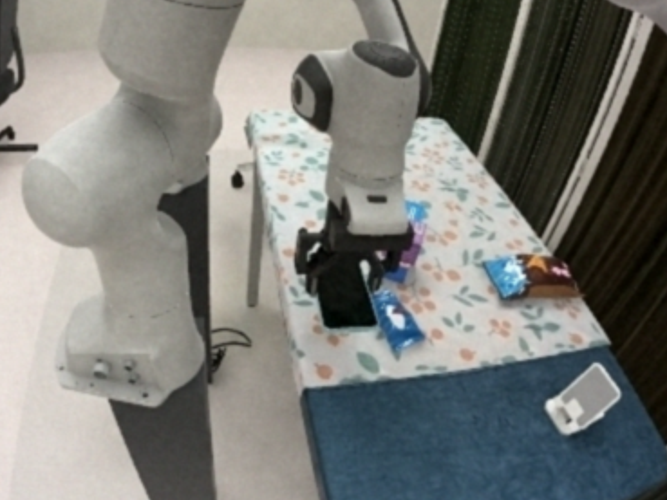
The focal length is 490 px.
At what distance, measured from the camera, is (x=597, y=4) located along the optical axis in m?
0.884

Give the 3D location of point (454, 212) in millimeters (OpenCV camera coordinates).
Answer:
(272, -84, 1073)

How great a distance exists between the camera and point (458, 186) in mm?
1162

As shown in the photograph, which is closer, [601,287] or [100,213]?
[100,213]

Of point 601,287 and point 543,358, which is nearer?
point 543,358

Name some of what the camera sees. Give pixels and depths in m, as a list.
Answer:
- white phone stand [572,401]: 0.666 m
- blue small snack packet [396,316]: 0.760 m

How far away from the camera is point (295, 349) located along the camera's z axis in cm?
72.6

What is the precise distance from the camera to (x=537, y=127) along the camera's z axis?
3.914ft

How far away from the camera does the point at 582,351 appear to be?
80.7 centimetres

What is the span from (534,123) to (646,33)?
49.1 centimetres

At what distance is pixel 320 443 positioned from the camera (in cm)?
61.2

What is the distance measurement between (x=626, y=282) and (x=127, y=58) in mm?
1070

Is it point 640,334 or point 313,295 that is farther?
point 640,334

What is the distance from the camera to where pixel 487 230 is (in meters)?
1.041

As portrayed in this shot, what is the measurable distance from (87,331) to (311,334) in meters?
0.335

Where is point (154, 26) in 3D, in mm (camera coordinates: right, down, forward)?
(-126, -161, 308)

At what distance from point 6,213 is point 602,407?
91.98 inches

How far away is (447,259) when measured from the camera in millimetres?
941
